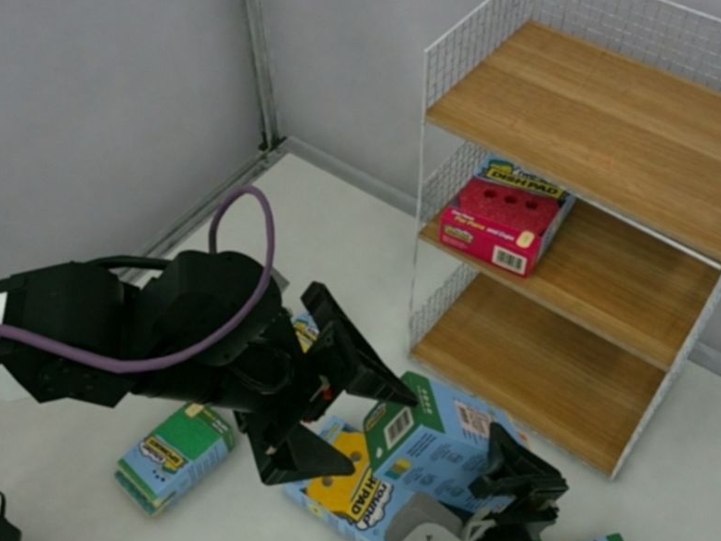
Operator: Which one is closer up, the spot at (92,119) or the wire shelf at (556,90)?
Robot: The wire shelf at (556,90).
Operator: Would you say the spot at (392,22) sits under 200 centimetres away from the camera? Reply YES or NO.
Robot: YES.
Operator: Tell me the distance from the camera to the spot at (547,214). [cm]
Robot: 81 centimetres.
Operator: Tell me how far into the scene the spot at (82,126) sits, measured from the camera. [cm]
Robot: 104 centimetres.
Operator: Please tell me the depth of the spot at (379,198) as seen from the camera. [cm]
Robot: 126 centimetres.
